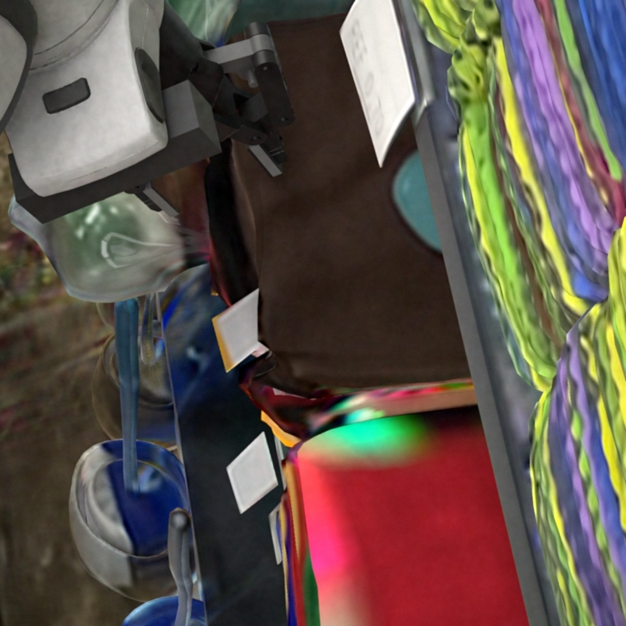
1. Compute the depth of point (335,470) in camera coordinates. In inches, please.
38.8 inches.
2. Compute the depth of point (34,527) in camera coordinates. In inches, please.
64.4 inches.
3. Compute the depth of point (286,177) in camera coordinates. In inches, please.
39.7 inches.
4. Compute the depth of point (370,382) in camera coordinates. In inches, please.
37.7 inches.
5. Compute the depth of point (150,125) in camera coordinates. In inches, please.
31.2 inches.
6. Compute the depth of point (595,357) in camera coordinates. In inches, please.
24.9 inches.
